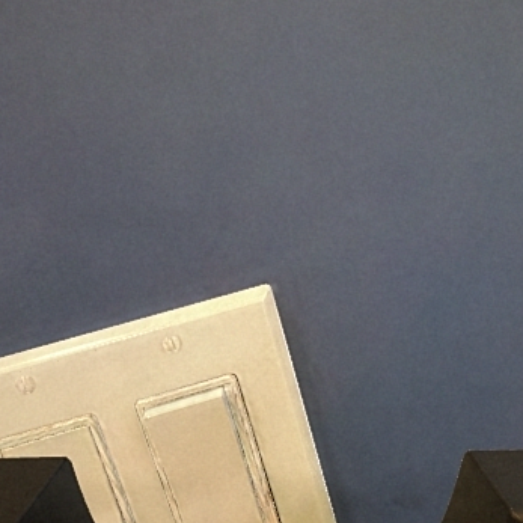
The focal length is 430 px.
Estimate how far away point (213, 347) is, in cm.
13.7
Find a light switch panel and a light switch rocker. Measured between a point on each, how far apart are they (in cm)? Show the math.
Light switch panel: at (222, 345), depth: about 13.7 cm
Light switch rocker: at (193, 451), depth: about 13.8 cm
Offset in the image plane: about 3.5 cm
Depth offset = 13.8 - 13.7 = 0.1 cm
Straight-line distance = sqrt(offset in the image plane^2 + depth offset^2) = sqrt(3.5^2 + 0.1^2) = 3.5 cm
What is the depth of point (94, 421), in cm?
13.6
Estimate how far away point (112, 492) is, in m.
0.140
